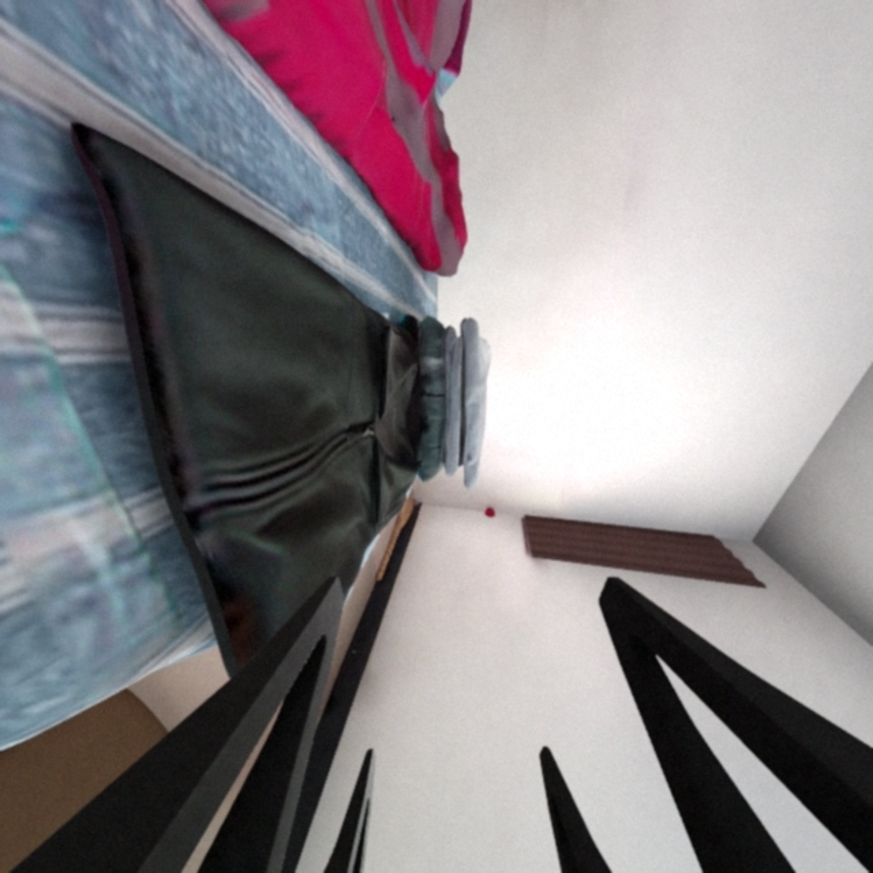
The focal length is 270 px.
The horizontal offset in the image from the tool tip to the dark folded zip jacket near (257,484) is 10.1cm left.
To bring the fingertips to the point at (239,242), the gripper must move 10.4cm left, 11.4cm up and 9.2cm forward.
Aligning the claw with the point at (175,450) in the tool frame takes 11.9cm left and 3.4cm up.
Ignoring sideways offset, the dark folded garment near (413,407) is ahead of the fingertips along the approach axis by 36.1cm.
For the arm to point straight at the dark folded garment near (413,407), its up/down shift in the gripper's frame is 6.4cm down.
